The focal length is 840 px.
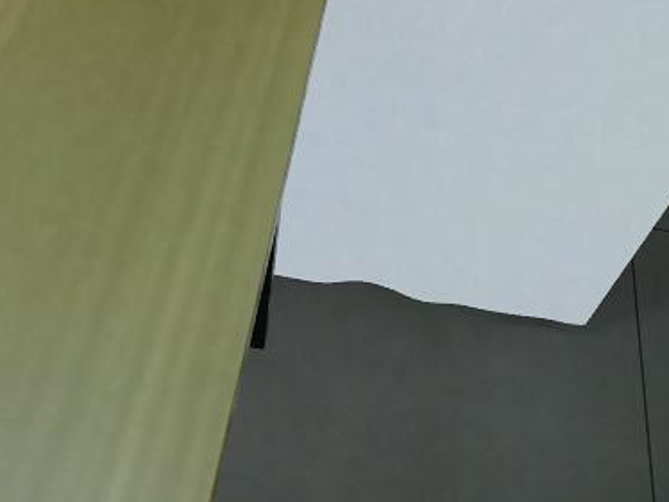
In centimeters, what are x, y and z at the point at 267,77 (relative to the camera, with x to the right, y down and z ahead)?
(-3.0, -7.8, 38.1)

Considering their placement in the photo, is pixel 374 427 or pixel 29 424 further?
pixel 374 427

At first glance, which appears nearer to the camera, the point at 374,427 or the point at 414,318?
the point at 374,427

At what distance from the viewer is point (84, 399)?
283 millimetres

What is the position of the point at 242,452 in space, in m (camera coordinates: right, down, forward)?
(-0.114, 0.251, 1.049)

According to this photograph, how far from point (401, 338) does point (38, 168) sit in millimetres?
875

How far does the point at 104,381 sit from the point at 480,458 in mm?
867

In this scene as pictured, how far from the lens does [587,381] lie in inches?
45.89

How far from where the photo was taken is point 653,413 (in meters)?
1.148

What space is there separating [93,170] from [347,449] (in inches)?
31.11

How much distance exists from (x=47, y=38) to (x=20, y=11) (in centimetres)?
2.1

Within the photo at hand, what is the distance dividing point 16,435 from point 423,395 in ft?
2.915

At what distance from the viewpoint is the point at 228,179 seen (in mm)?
344

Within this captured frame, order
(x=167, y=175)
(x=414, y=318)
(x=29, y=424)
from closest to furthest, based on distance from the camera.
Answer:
(x=29, y=424) → (x=167, y=175) → (x=414, y=318)

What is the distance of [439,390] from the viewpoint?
113.1 cm

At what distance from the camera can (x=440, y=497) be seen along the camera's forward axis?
1044 mm

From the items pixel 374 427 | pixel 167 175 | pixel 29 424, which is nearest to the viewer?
pixel 29 424

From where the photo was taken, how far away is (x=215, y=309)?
308 millimetres

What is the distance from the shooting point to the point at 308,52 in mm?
394

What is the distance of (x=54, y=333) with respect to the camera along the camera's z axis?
29.5 centimetres

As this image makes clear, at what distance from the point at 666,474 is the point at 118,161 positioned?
98.0 cm

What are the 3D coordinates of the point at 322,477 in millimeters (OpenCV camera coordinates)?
(-14, 282, 1042)

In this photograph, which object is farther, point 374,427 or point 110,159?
point 374,427
